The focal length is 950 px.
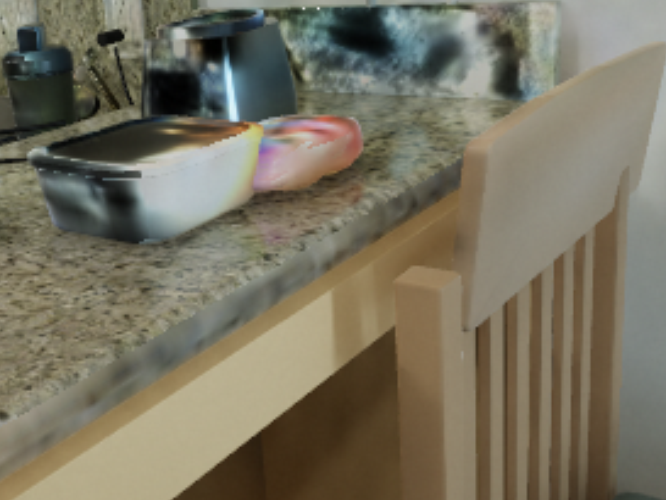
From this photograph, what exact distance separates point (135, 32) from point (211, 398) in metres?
0.85

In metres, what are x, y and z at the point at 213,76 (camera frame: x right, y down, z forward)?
(-0.125, -0.180, 0.971)

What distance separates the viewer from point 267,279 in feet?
2.08

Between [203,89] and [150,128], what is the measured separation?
0.664ft

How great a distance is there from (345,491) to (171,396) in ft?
2.88

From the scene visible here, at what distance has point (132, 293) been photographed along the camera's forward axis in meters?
0.60

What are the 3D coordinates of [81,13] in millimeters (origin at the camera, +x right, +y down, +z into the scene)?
(-373, -353, 1357)

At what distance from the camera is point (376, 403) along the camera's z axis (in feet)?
4.27

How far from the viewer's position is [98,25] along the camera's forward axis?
1347 mm

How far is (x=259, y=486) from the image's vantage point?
1458 millimetres

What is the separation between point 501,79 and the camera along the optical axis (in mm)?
1066

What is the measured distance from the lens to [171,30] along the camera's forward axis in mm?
981

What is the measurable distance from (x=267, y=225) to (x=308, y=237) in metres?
0.04

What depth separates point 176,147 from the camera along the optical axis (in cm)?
71.5
